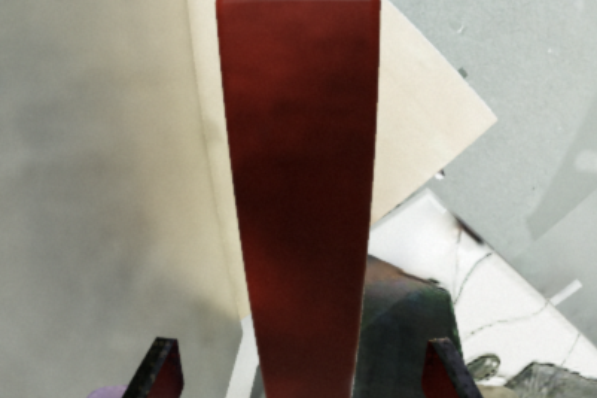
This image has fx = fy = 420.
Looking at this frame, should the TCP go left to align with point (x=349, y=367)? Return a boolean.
false

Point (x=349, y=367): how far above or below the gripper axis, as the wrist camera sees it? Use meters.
down: 0.016 meters

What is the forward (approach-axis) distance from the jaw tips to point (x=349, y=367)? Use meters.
0.007 meters

